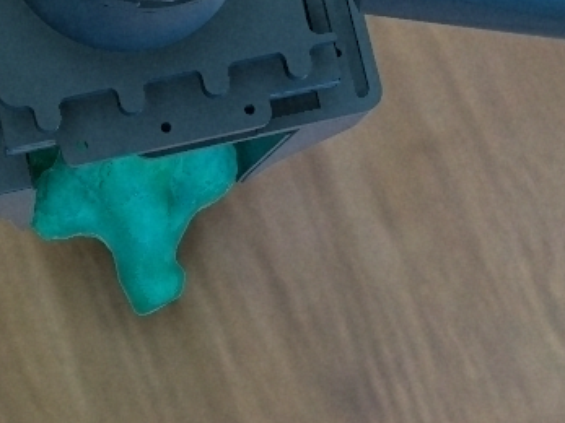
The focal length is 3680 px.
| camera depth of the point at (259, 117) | 33.6 inches |
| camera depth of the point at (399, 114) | 38.4 inches |
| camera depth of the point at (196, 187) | 36.6 inches |
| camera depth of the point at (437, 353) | 37.2 inches |
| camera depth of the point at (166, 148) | 34.0 inches |
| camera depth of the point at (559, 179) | 38.1 inches |
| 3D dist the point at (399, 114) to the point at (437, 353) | 2.7 inches |
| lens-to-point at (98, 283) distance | 37.5 inches |
